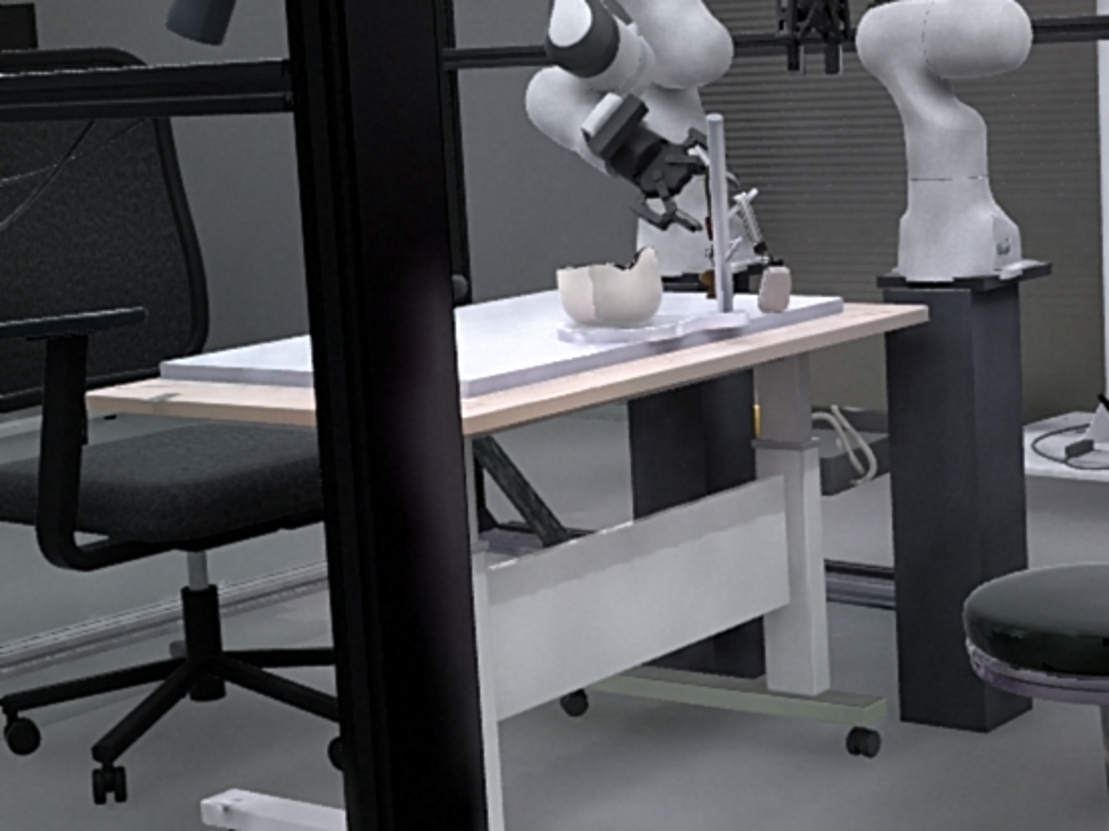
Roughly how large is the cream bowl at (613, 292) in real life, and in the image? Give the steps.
Real size ~ 12.4 cm
Edges: (562, 306), (660, 281)
Size in the image = sqrt((660 - 562)**2 + (306 - 281)**2) = 101 px
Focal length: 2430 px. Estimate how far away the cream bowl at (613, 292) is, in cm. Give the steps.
Distance from the camera = focal length * real size / size in the image = 2430 * 12.4 / 101 = 298.3 cm
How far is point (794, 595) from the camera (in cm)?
333.5
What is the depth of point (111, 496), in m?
3.276
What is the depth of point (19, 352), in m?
3.584
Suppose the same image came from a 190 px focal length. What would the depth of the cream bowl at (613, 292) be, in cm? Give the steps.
Distance from the camera = focal length * real size / size in the image = 190 * 12.4 / 101 = 23.3 cm
